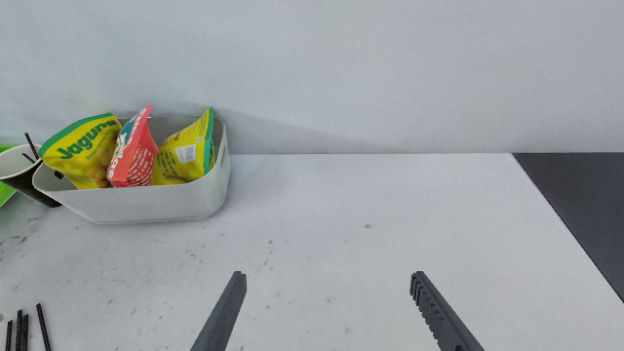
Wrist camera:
Given the dark brown stirrer at (47,339) and the red snack bag at (128,156), the closer one to the gripper is the red snack bag.
Along the tool axis, the light grey snack basket at (195,204) sits beyond the tool tip by 24.3 cm.
The straight-line distance between the gripper tips and the surface at (441,119) is 42.9 cm.
To face the surface at (454,298) head-on, the hand should translate 18.7 cm to the right and 15.4 cm down.
For the fingers to line up with the light grey snack basket at (195,204), the hand should shift 18.9 cm to the left.
